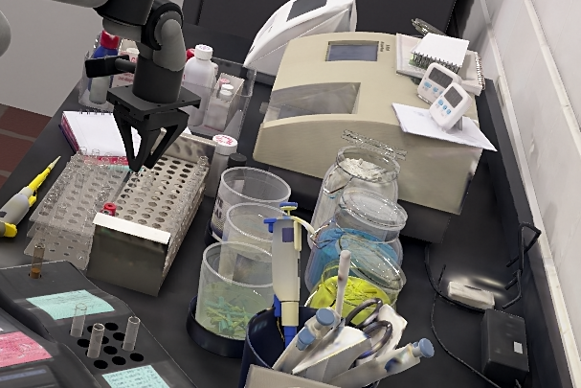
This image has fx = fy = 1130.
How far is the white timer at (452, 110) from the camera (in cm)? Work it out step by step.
Physical span ≈ 6.2 cm
Opposite edges: (439, 126), (467, 94)
Span in the image = sqrt((467 - 439)^2 + (126 - 94)^2) = 43 px
Distance = focal length * physical span / span in the image = 1130 * 6.2 / 43 = 162.9 cm
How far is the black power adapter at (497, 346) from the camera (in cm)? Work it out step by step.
Physical span ≈ 5.7 cm
Opposite edges: (481, 347), (526, 346)
Span in the image = sqrt((526 - 481)^2 + (347 - 346)^2) = 45 px
Distance = focal length * physical span / span in the image = 1130 * 5.7 / 45 = 143.1 cm
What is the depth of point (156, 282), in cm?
143.0
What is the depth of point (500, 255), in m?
1.757
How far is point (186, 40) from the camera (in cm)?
233.6
